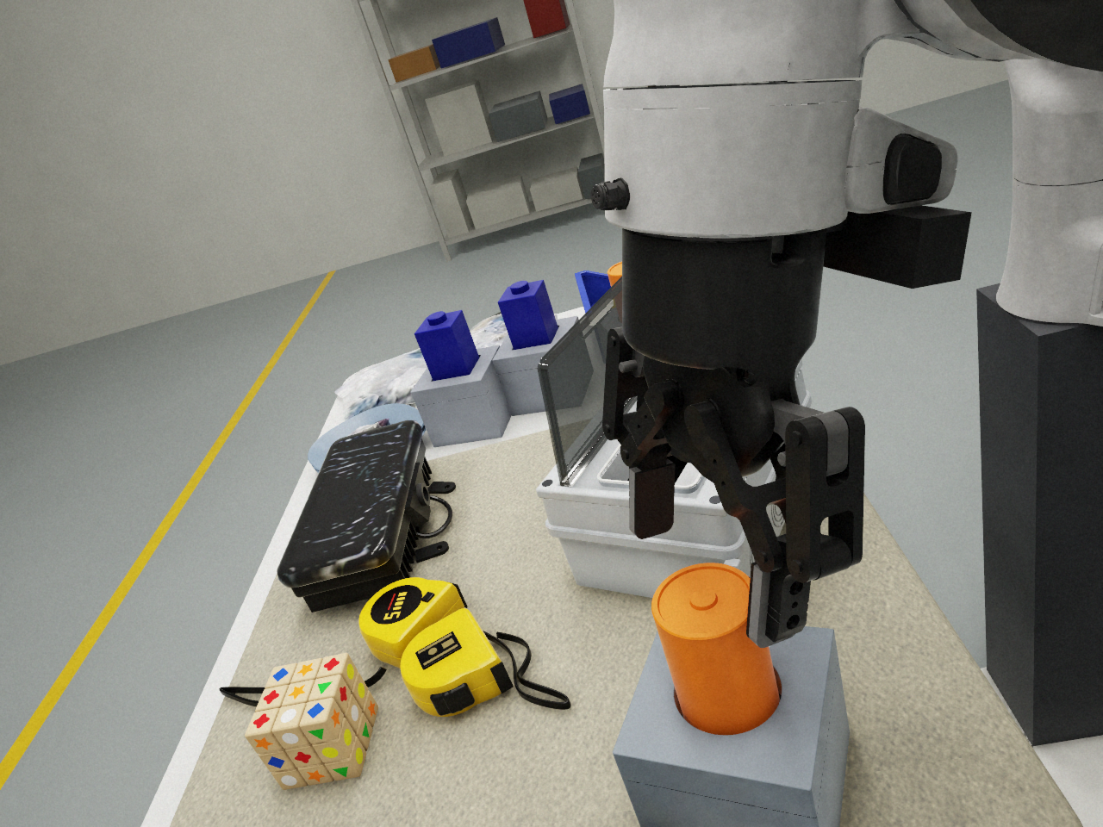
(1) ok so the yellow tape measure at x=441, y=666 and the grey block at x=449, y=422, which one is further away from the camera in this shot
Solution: grey block
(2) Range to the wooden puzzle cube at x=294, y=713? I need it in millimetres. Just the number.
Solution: 489
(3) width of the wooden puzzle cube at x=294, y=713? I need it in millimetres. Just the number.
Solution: 90
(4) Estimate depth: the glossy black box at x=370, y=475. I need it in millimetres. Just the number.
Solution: 717
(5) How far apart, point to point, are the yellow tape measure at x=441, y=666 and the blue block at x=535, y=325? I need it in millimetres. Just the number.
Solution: 491
